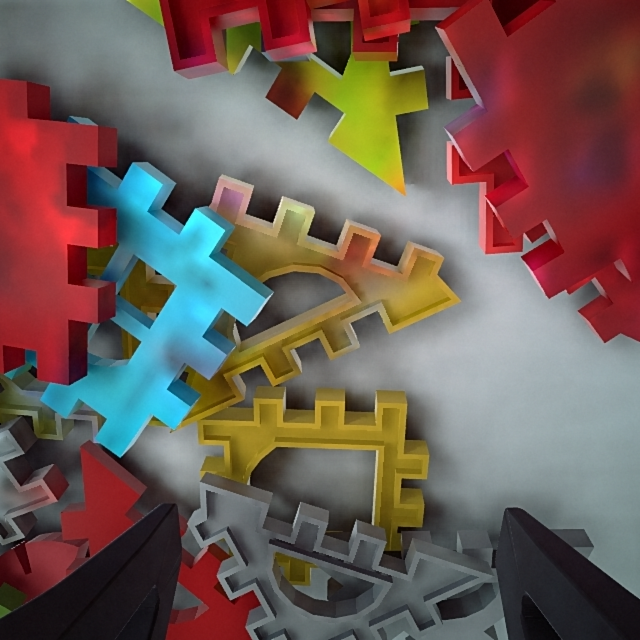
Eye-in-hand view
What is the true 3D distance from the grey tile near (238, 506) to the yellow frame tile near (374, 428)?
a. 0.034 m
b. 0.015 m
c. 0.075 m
a.
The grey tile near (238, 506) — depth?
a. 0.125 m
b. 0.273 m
a.
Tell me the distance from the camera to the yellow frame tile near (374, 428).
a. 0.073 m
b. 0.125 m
b.
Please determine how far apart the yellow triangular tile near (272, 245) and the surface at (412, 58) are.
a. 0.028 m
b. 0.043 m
b.
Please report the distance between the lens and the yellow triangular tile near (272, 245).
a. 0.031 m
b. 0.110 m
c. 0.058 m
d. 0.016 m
b.
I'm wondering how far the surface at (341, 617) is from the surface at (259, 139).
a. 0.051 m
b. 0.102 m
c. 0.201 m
b.
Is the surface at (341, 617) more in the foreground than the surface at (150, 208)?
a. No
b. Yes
a.
